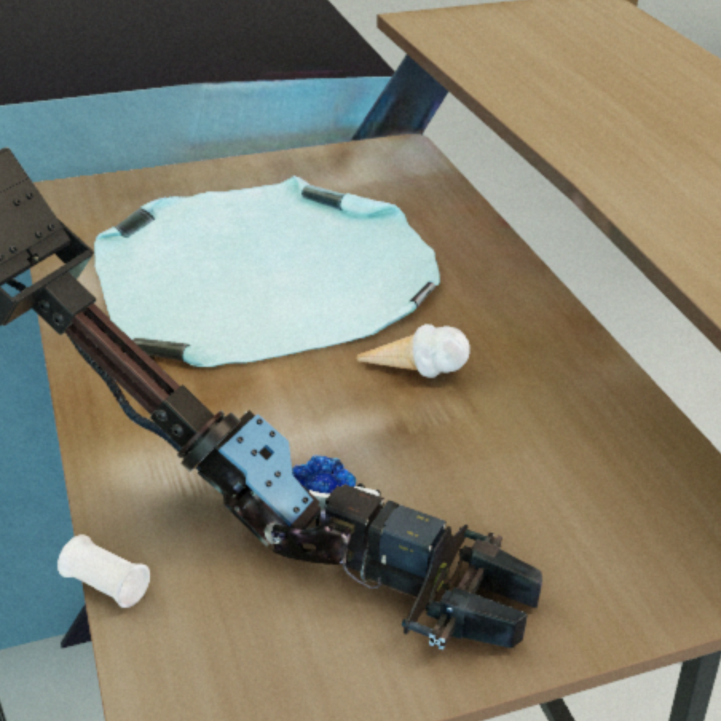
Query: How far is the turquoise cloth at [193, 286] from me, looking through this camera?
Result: 1.033 m
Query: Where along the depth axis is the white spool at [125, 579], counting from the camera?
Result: 0.699 m
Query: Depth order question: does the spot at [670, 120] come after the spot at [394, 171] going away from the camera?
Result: nope
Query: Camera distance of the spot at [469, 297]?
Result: 1.019 m
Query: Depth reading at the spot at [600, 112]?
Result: 1.044 m
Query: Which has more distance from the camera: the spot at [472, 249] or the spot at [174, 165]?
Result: the spot at [174, 165]
